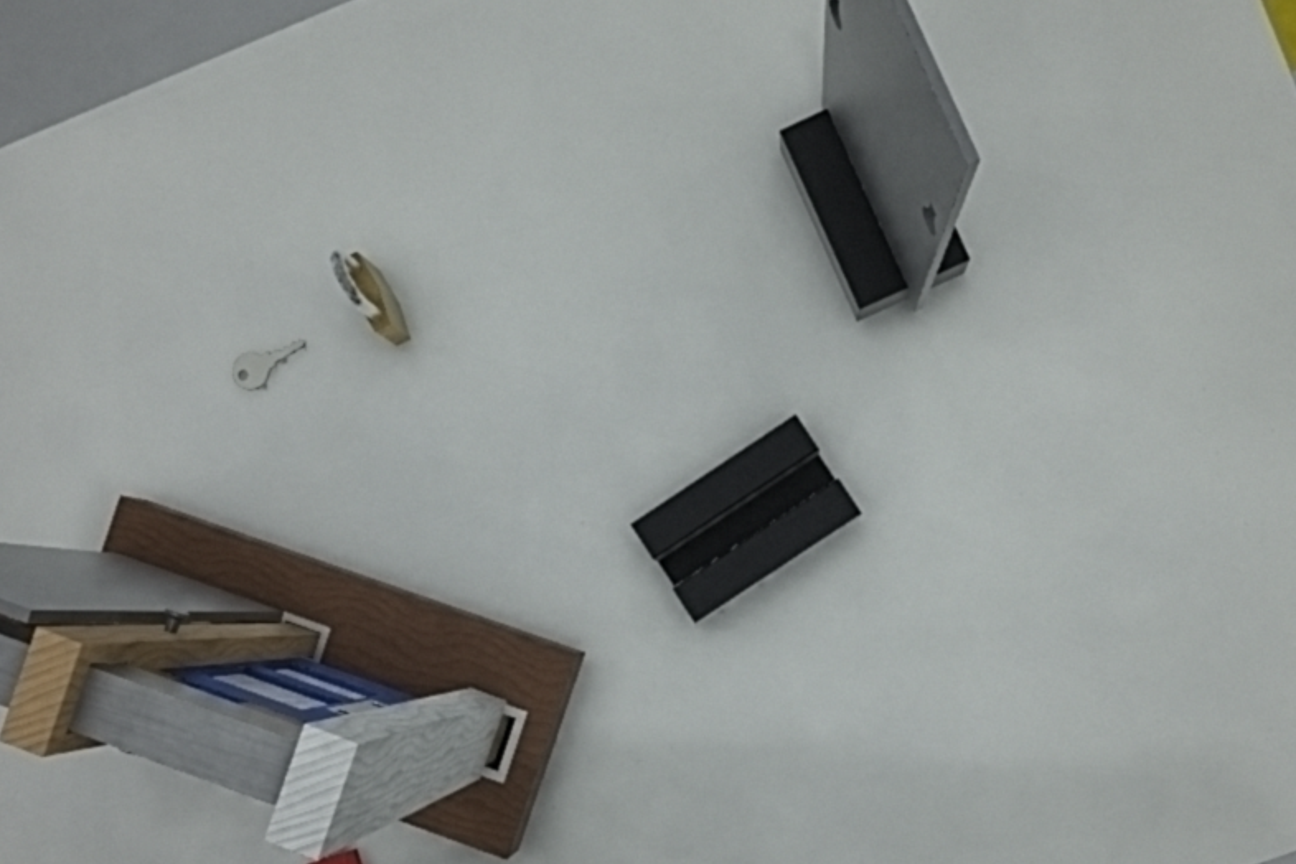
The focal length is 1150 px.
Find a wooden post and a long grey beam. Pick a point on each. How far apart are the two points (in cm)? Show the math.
Wooden post: at (33, 693), depth ≈ 39.5 cm
Long grey beam: at (116, 690), depth ≈ 40.4 cm
Difference in the image plane ≈ 2.4 cm
Depth difference = 40.4 − 39.5 = 0.9 cm
Total distance = √(difference in the image plane² + depth difference²) = √(2.4² + 0.9²) = 2.6 cm
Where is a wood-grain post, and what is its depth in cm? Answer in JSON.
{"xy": [353, 782], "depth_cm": 39.5}
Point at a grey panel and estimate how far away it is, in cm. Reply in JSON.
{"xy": [904, 89], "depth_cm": 43.2}
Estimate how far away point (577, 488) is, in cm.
60.6
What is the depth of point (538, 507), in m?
0.607
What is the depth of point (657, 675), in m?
0.601
